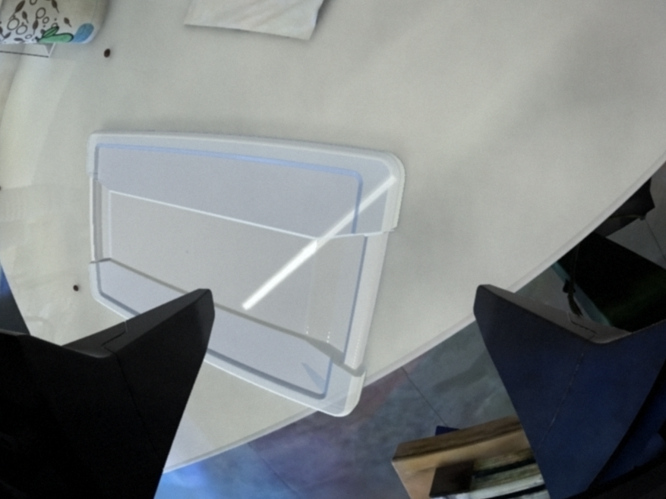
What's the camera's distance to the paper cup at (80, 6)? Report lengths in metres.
Roughly 0.206 metres.
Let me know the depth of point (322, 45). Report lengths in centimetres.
Somewhere near 17.9 centimetres.
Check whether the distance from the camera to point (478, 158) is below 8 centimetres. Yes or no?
no
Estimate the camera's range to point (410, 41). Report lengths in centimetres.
Close to 16.2 centimetres.
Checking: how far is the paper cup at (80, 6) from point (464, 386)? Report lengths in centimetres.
Roughly 128.6 centimetres.
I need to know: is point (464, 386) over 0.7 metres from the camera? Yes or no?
yes
